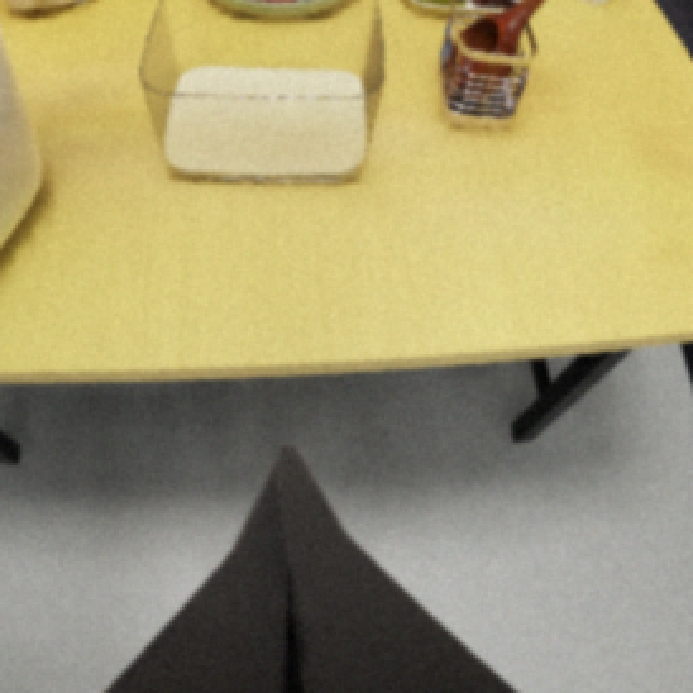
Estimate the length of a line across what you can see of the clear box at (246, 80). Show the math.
Actual span ≈ 20.9 cm
Edge pixels: (139, 80), (383, 80)
Span in the image = 383 - 139 = 244 px
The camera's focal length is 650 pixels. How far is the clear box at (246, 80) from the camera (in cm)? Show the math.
Distance from the camera = focal length · actual span / span in the image = 650 · 20.9 / 244 = 55.7 cm
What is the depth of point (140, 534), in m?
1.095
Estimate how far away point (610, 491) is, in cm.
114.4
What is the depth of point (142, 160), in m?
0.596
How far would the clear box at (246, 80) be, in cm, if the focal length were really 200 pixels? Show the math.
Distance from the camera = focal length · actual span / span in the image = 200 · 20.9 / 244 = 17.1 cm
